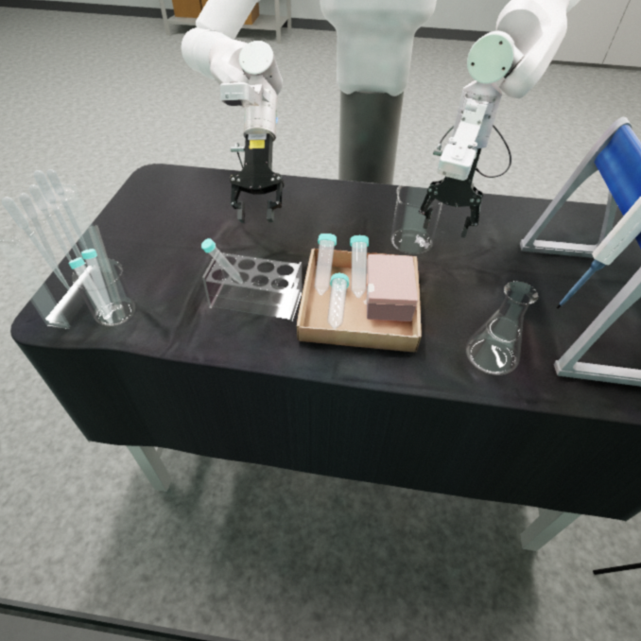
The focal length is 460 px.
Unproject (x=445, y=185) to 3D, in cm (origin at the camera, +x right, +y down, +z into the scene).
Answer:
(20.7, -22.2, 76.2)

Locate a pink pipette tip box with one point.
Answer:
[396,288]

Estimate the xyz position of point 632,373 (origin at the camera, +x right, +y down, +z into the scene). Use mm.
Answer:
(490, 84, 723)

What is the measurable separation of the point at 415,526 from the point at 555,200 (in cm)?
92.6

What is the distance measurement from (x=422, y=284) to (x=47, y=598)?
1210mm

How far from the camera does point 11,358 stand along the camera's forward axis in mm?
1666

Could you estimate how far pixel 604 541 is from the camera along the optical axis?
1.272 m

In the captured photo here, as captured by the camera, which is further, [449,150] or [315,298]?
[315,298]

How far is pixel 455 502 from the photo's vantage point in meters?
1.338

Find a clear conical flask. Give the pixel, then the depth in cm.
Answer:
(495,337), 69.6 cm

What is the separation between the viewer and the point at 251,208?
1040mm

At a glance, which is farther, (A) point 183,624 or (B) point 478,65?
(A) point 183,624

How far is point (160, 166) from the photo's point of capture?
3.791ft

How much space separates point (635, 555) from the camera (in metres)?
1.248

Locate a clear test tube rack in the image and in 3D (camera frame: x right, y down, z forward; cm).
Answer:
[262,296], at (-10.6, -4.4, 84.1)

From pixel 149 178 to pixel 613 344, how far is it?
104.7 cm

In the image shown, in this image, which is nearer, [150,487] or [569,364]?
[569,364]

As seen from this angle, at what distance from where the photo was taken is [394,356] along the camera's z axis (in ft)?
2.497

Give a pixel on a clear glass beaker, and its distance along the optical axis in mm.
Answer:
(104,310), 760 mm

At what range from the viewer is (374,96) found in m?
1.163

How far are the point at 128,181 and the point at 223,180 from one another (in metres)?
0.228
